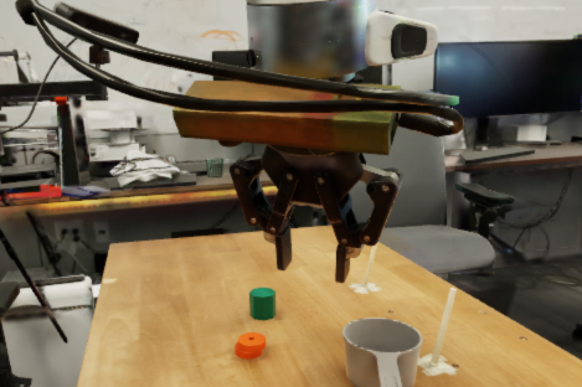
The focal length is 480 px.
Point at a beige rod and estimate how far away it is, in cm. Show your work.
Location: (444, 319)
Edges: (432, 367), (452, 287)
Apparent size = sqrt((452 - 432)**2 + (367 - 287)**2) = 82 px
True size ~ 10.0 cm
Distance = focal length * true size / apparent size = 480 * 10.0 / 82 = 58.5 cm
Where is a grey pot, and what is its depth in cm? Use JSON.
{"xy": [374, 341], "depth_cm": 58.7}
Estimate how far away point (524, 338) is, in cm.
64.5
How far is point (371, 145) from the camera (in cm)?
26.1
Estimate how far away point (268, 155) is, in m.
0.39
